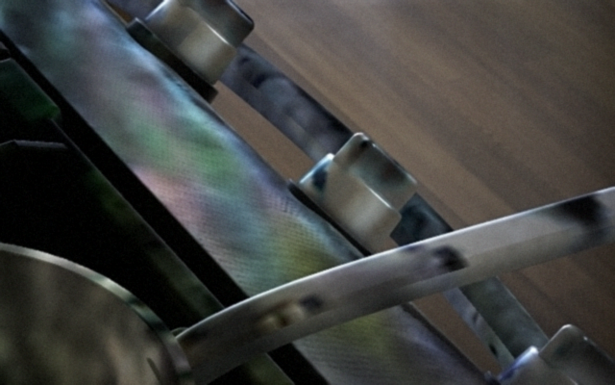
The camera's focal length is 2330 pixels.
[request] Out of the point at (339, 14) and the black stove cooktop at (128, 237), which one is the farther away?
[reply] The farther one is the point at (339, 14).
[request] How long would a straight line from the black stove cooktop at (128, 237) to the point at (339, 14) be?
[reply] Looks like 1.97 metres.
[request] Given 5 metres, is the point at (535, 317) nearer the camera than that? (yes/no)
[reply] yes
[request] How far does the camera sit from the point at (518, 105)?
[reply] Depth: 2.64 metres.
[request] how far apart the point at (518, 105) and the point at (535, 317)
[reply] Straight line: 0.39 metres.
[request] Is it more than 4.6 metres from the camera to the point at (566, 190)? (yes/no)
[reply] no
